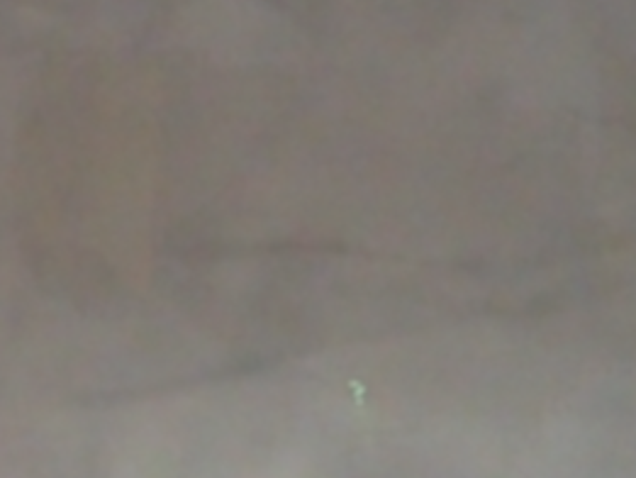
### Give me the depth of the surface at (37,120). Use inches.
8.1

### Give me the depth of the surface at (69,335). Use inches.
8.3

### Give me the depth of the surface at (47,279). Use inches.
8.3

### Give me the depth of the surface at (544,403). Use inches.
8.3

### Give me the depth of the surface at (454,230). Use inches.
8.1

